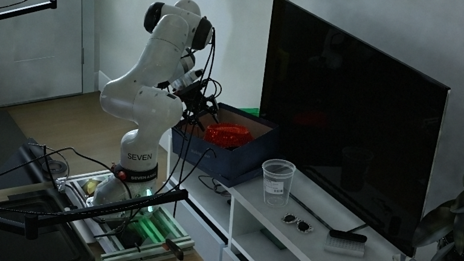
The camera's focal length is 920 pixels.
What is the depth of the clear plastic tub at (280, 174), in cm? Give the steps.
Actual span ≈ 16.7 cm
Edge pixels: (279, 159), (279, 207)
Span in pixels = 207 − 159 = 48 px
Depth = focal length × actual span ÷ span in pixels = 920 × 16.7 ÷ 48 = 320.1 cm
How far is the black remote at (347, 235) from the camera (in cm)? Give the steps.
Actual span ≈ 12.2 cm
Edge pixels: (329, 232), (366, 239)
Span in pixels = √((366 − 329)² + (239 − 232)²) = 38 px
Depth = focal length × actual span ÷ span in pixels = 920 × 12.2 ÷ 38 = 295.4 cm
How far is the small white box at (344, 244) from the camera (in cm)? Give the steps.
Actual span ≈ 12.5 cm
Edge pixels: (325, 241), (364, 248)
Span in pixels = √((364 − 325)² + (248 − 241)²) = 40 px
Depth = focal length × actual span ÷ span in pixels = 920 × 12.5 ÷ 40 = 287.5 cm
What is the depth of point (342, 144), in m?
3.108
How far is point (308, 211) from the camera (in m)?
3.156
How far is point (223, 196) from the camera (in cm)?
363.8
